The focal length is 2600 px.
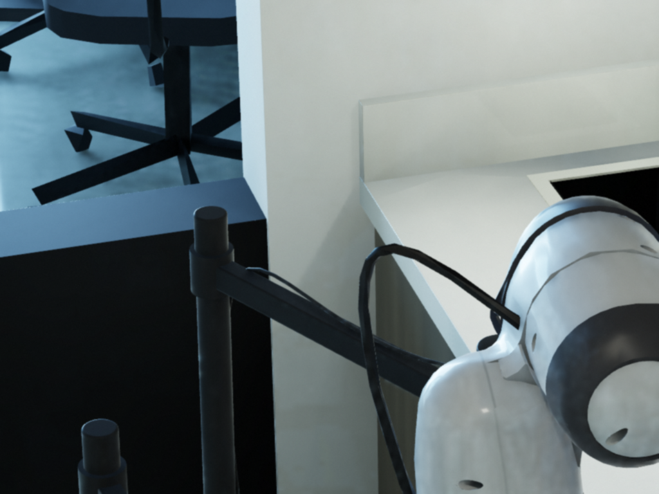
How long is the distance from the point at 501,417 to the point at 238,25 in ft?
5.53

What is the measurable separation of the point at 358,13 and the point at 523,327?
5.061ft

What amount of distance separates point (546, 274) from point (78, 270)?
1638mm

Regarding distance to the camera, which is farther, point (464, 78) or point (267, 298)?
point (464, 78)

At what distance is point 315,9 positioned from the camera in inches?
123.36

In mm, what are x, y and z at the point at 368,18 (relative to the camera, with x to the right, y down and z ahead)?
(47, -277, 3158)

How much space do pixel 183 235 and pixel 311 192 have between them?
0.17 m

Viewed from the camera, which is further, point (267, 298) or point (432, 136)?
point (432, 136)

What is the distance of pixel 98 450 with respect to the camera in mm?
2222

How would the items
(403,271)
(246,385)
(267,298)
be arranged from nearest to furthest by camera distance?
(267,298)
(403,271)
(246,385)

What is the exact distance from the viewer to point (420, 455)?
5.478ft

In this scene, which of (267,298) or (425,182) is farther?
(425,182)

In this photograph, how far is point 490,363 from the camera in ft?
5.43

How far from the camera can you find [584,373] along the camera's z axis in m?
1.55

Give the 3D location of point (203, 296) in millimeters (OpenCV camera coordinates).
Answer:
(-119, 47, 2464)

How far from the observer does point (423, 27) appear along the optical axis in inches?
125.36

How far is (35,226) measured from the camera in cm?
324.7

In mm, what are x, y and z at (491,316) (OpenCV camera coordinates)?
(107, 46, 1716)

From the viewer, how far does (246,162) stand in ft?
10.91

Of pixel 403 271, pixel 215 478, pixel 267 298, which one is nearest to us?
pixel 267 298

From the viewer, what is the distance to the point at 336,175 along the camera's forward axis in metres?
3.24

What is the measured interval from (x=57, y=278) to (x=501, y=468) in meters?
1.64

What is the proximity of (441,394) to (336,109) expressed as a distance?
1.57 meters
